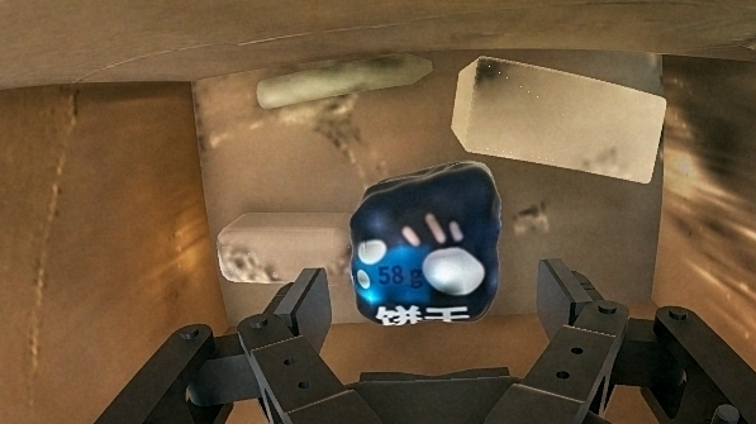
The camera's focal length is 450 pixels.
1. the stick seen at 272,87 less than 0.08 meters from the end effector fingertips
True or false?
False
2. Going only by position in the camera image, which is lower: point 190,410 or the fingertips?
Point 190,410 is lower in the camera image.
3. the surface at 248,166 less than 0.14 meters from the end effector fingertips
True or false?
True
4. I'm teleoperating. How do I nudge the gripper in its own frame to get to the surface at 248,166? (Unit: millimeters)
The gripper should go 82 millimeters to the left, 37 millimeters up and 48 millimeters forward.
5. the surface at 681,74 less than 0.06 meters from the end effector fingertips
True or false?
False
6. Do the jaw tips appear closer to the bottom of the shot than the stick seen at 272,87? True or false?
True.
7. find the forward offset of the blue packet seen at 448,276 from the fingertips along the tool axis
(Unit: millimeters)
The blue packet seen at 448,276 is 5 millimeters ahead.
